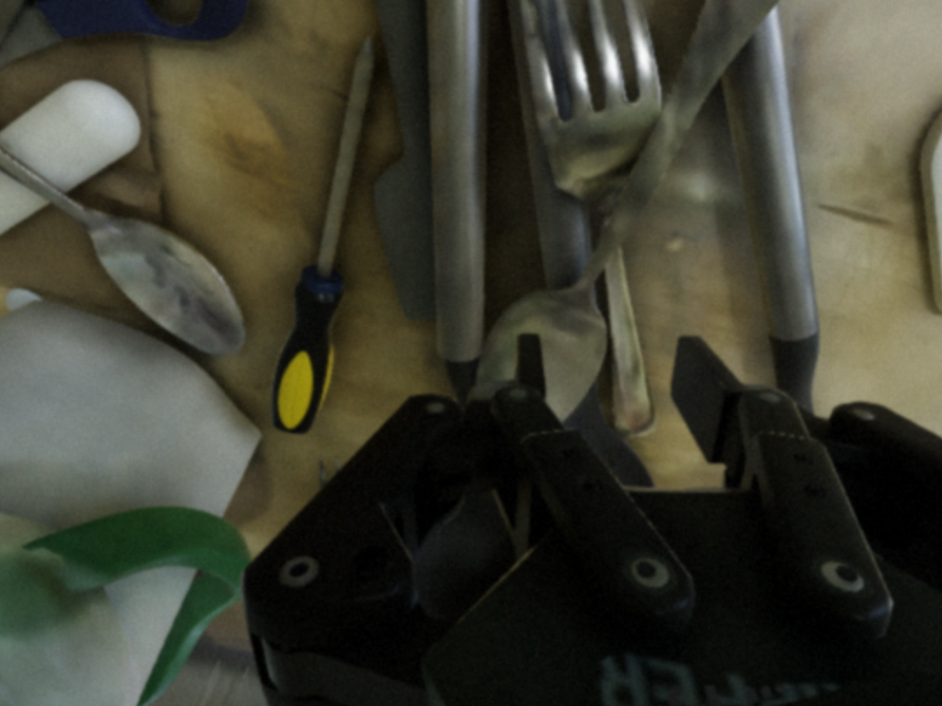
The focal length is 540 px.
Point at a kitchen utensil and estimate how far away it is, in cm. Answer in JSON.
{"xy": [464, 263], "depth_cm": 21.0}
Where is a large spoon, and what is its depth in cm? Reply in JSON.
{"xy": [754, 102], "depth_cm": 17.9}
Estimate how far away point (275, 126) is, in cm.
21.9
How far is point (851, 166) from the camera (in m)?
0.212
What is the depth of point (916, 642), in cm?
7.0
